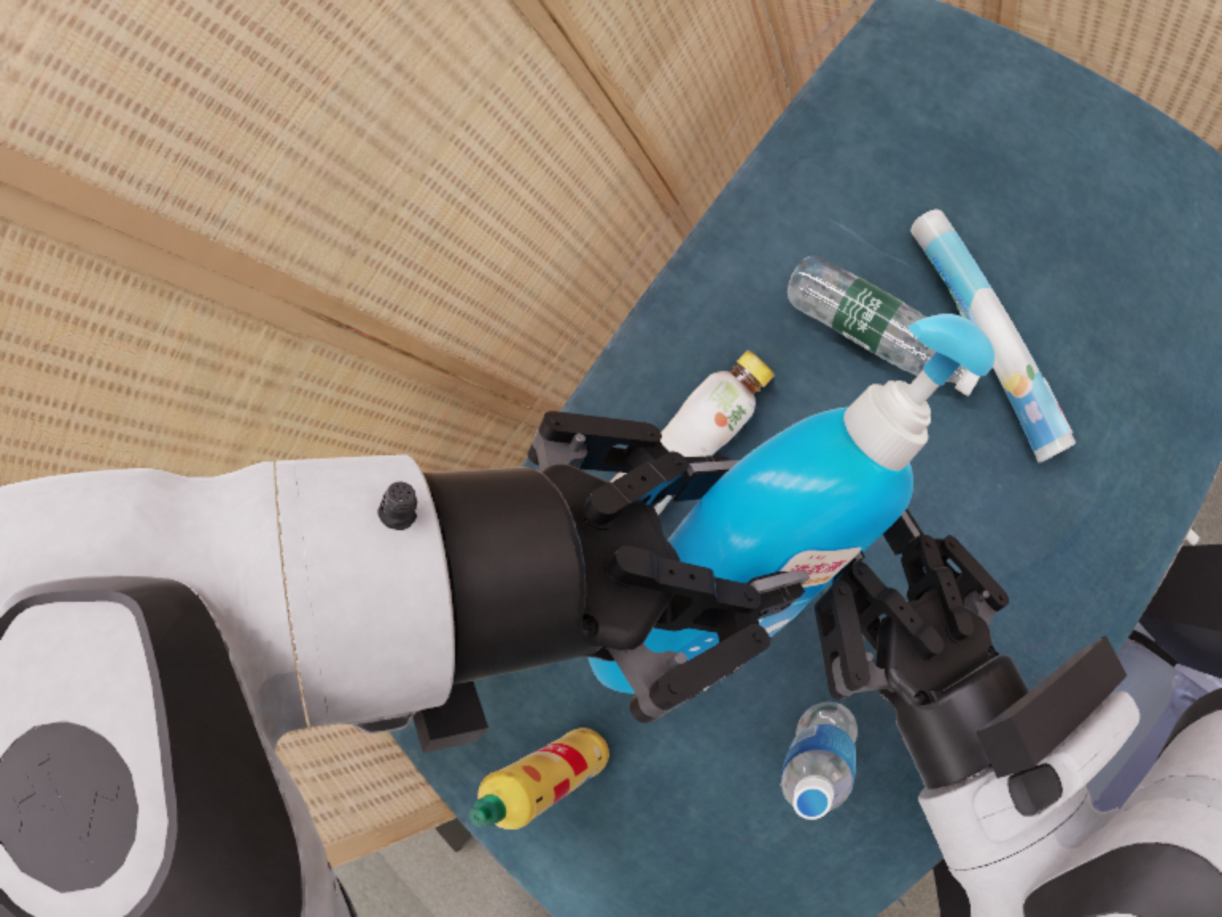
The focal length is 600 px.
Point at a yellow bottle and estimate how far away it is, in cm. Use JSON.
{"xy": [564, 760], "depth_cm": 57.7}
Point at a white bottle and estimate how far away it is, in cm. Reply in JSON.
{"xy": [710, 429], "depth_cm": 61.3}
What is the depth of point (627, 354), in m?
0.729
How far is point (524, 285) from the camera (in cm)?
93.3
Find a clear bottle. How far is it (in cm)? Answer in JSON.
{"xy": [809, 287], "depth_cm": 58.7}
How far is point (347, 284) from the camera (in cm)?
68.4
